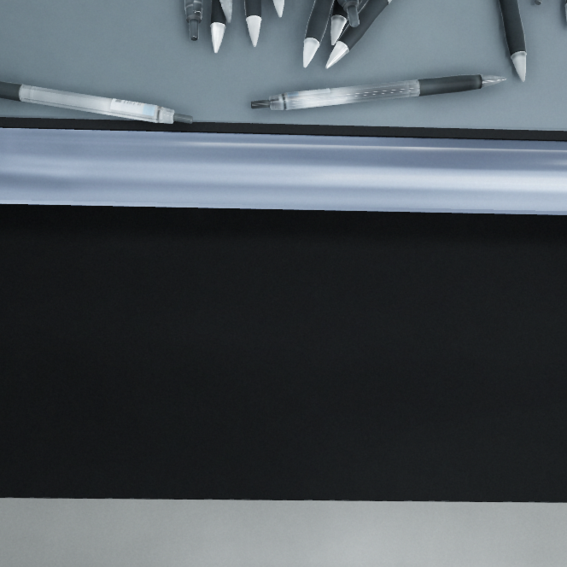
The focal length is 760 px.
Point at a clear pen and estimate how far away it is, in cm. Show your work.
Position in the image: (380, 89)
Opposite edges: (251, 104), (506, 78)
Size in pixels = √((506 − 251)² + (104 − 78)²) = 256 px
Physical size ≈ 14.1 cm
Depth = focal length × physical size / size in pixels = 760 × 14.1 / 256 = 41.9 cm
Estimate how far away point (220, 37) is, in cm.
42.1
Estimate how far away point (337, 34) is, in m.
0.414
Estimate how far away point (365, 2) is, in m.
0.432
